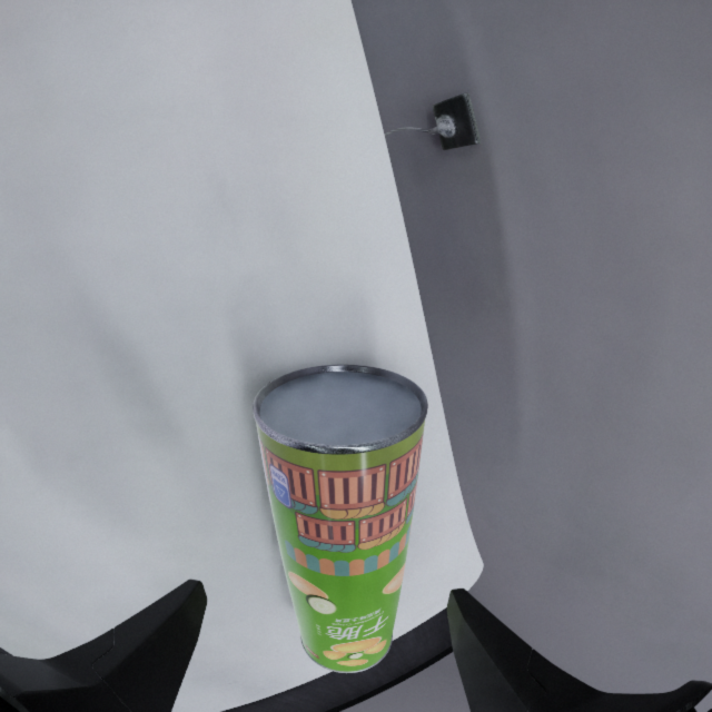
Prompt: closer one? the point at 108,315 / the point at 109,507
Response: The point at 108,315

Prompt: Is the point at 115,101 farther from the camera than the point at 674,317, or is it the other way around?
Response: The point at 674,317

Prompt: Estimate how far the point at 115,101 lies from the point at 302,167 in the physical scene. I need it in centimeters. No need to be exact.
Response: About 9 cm

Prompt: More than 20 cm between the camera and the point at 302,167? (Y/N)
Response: N

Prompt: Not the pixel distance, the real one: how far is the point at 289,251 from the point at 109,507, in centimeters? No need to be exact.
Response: About 16 cm

